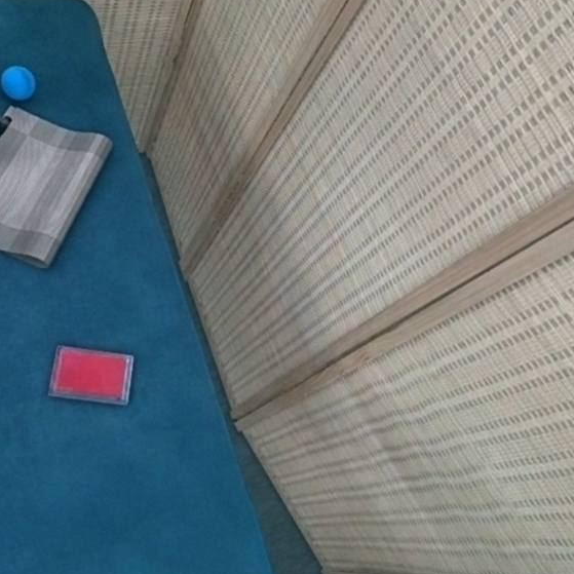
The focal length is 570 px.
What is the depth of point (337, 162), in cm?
105.4
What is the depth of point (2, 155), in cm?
109.8
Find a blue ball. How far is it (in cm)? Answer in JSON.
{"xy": [21, 80], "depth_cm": 111.7}
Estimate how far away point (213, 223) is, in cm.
160.9
